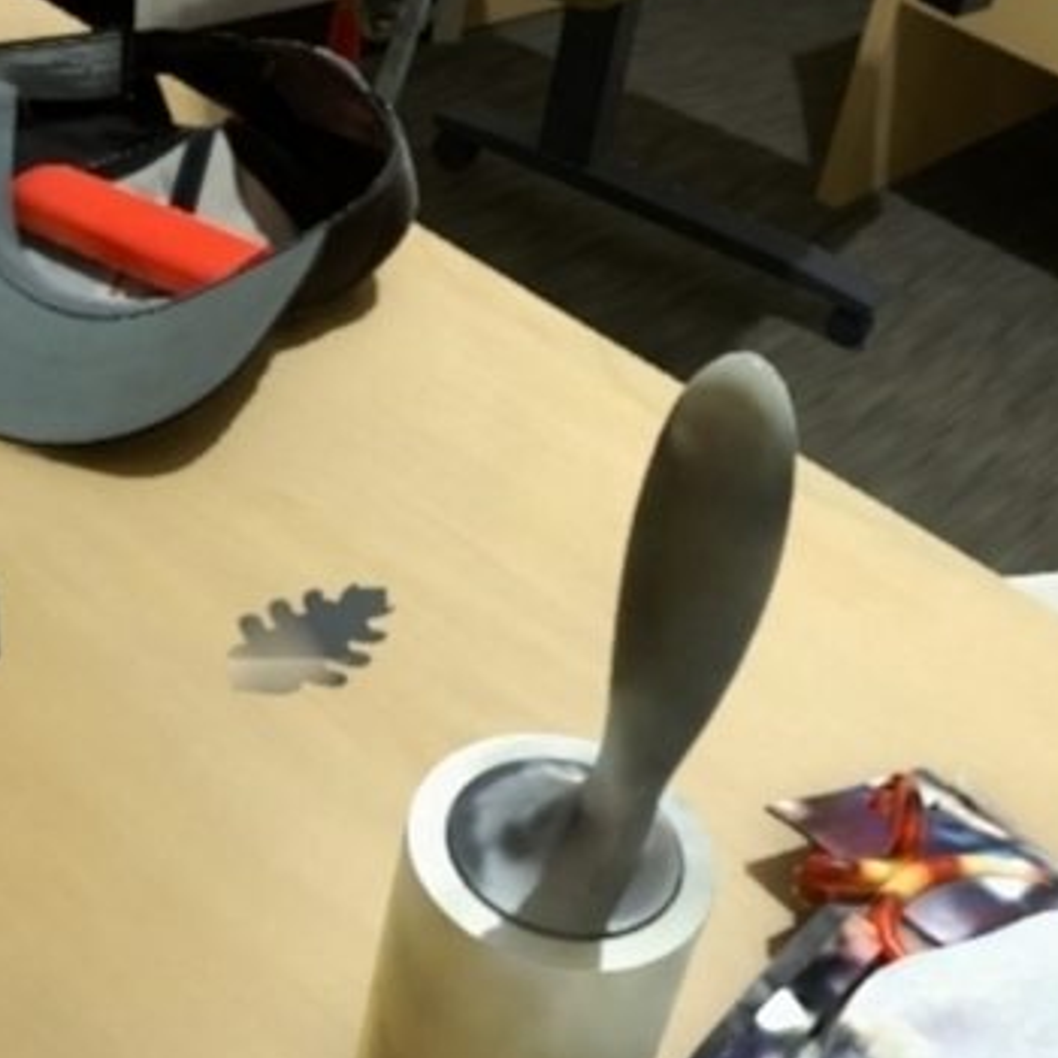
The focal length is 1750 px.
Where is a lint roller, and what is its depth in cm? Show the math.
Location: (533, 911)
Endpoints: (444, 761), (703, 825)
Apparent size = √((703 - 444)² + (825 - 761)²) = 267 px
Real size ≈ 5.8 cm
Distance = focal length × real size / apparent size = 1750 × 5.8 / 267 = 38.0 cm
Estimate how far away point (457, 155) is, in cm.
249.6
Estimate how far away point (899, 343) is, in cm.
241.8
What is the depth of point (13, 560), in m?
0.55
